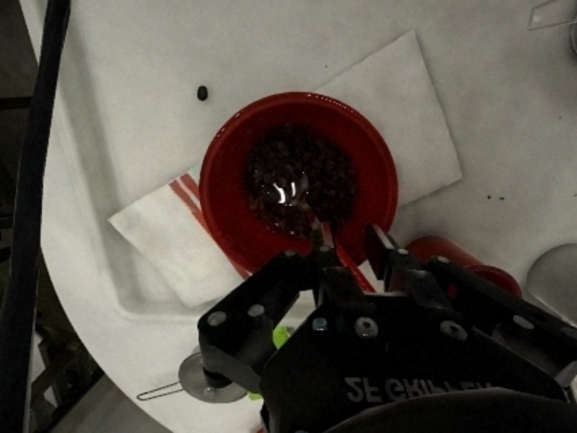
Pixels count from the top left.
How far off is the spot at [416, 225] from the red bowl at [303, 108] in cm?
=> 17.9 centimeters
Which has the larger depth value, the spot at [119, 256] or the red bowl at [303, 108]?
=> the spot at [119, 256]
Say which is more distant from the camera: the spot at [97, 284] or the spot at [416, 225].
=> the spot at [97, 284]
